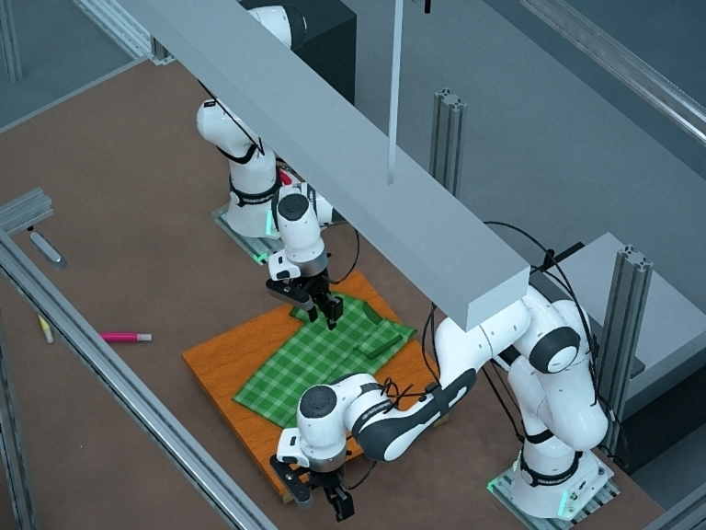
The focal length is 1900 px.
distance from the spot at pixel x=657, y=317 to the raised wooden platform at x=218, y=376: 1.4 metres
the raised wooden platform at x=218, y=376 depth (from camera): 4.3 metres
closer: the spot at pixel x=353, y=17 or the spot at pixel x=455, y=166: The spot at pixel x=455, y=166
viewer distance to the spot at pixel x=223, y=453: 4.3 metres
